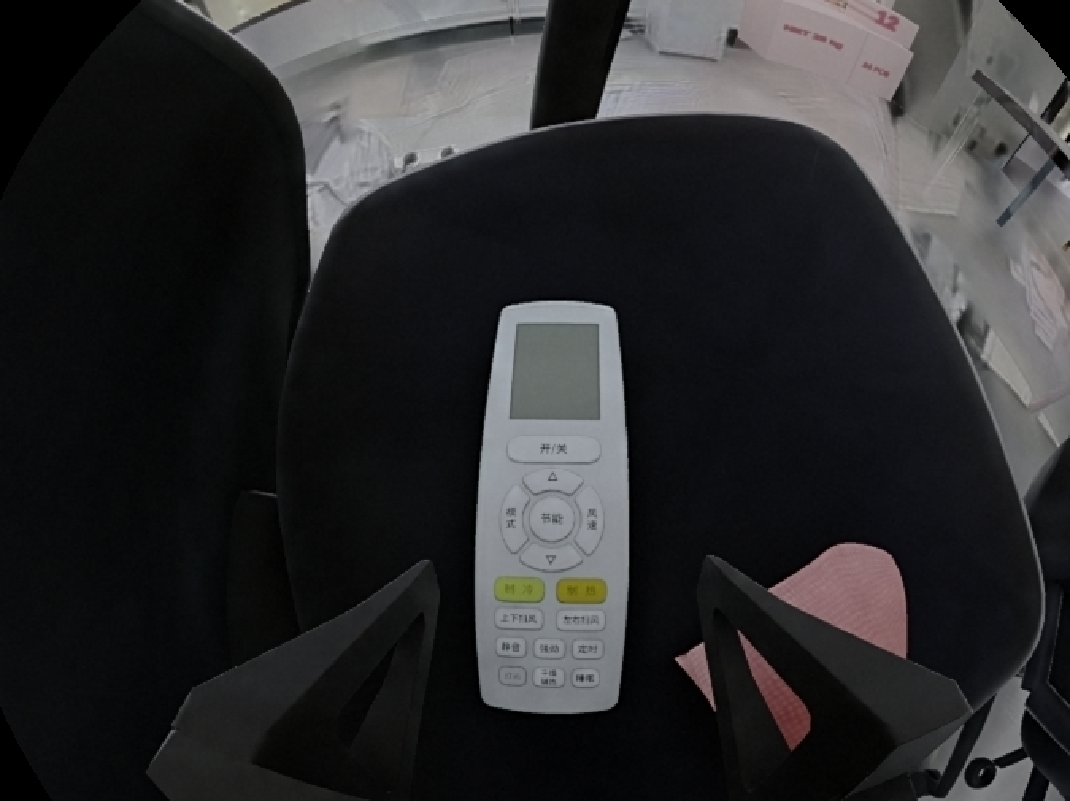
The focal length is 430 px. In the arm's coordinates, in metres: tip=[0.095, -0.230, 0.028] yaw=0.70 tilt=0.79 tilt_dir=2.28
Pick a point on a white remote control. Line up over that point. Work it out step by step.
White remote control: at (573, 576)
Where the gripper would land: (567, 580)
Offset right in the picture ≈ 0.002 m
Offset up in the picture ≈ 0.001 m
Picture right, in the arm's axes = (cos(yaw), sin(yaw)) = (cos(0.70), sin(0.70)) = (0.765, 0.644)
Picture up, in the arm's axes = (-sin(yaw), cos(yaw)) = (-0.644, 0.765)
Move = offset right · picture right + offset up · picture up = 0.002 · (0.765, 0.644) + 0.001 · (-0.644, 0.765) = (0.001, 0.002) m
Goal = tip + move = (0.095, -0.230) + (0.001, 0.002) = (0.096, -0.228) m
Length of the move = √(0.001² + 0.002²) = 0.002 m
Lined up before the move (within 0.02 m)? 0.002 < 0.02, so yes
